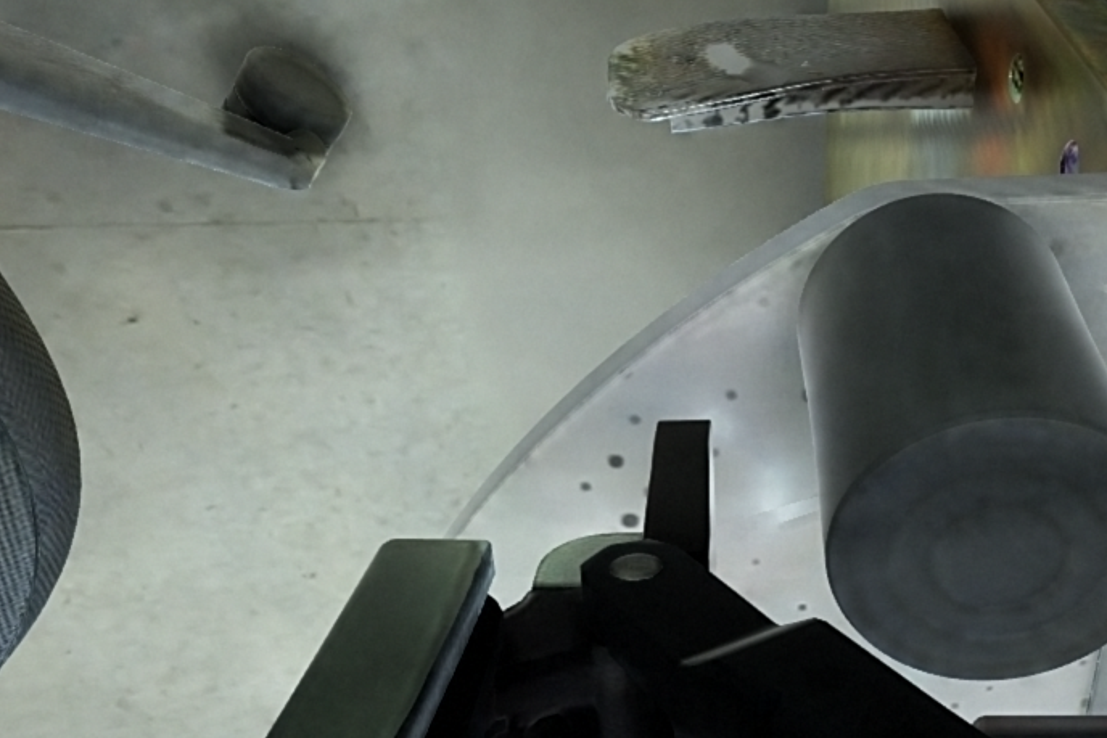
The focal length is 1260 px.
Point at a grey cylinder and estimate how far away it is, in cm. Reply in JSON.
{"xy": [935, 386], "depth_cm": 14.9}
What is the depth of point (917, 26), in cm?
33.3
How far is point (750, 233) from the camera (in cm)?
79.4
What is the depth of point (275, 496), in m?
0.919
